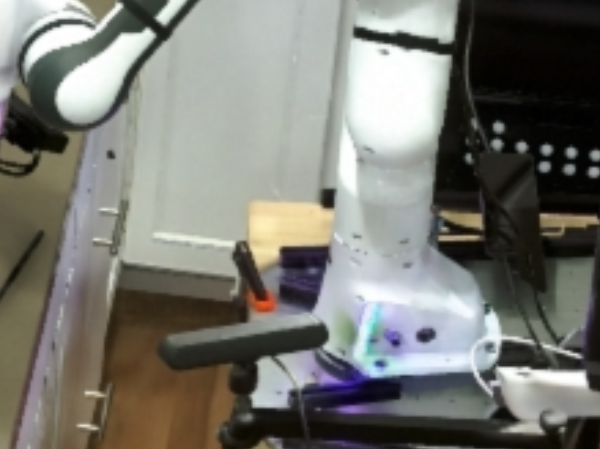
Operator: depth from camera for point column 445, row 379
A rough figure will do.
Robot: roughly 4.5 metres
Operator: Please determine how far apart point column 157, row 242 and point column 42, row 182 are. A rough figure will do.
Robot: roughly 1.3 metres
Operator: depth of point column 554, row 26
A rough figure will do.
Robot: roughly 5.5 metres
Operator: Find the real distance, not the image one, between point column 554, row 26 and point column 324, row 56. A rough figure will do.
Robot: roughly 0.3 metres
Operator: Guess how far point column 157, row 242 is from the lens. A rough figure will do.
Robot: roughly 5.8 metres
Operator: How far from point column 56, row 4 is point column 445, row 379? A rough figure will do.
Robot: roughly 0.7 metres
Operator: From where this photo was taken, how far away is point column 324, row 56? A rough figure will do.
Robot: roughly 5.6 metres
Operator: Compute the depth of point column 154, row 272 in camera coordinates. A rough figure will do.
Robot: roughly 5.8 metres
